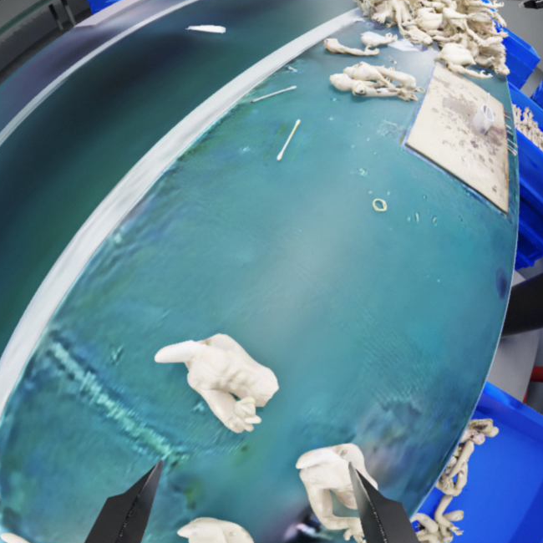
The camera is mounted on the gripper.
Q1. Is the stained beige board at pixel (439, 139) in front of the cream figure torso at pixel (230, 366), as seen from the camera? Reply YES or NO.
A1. NO.

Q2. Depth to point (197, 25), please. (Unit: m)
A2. 0.413

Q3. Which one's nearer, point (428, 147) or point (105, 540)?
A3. point (105, 540)

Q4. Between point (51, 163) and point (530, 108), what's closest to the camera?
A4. point (51, 163)

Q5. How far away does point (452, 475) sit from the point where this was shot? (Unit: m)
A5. 0.262

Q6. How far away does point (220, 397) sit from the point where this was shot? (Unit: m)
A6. 0.184

